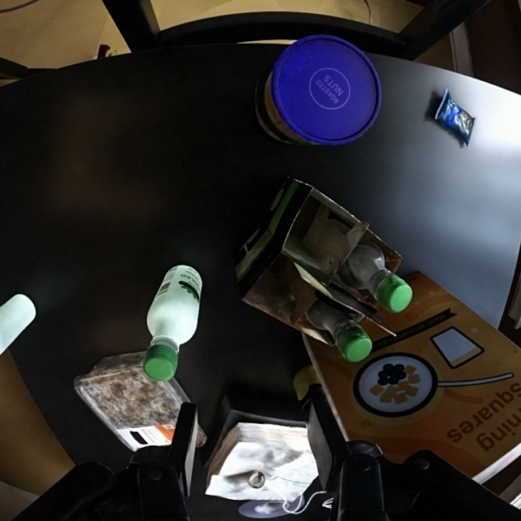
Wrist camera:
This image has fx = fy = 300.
the 3d offset from hand to the nut can at pixel (336,110) in hand frame
Answer in inches. Right 2.5 inches, up 6.6 inches and forward 3.8 inches.
the bottle packaging at pixel (276,274) or the white bottle at pixel (185,285) closer to fingers The white bottle.
Tell me the distance between the camera and the spot at pixel (236,152). Answer in inches. 12.8 inches.
The gripper needs to line up with the spot at pixel (236,152); what side-to-side move does that take? Answer in inches. Left 0.5 inches.
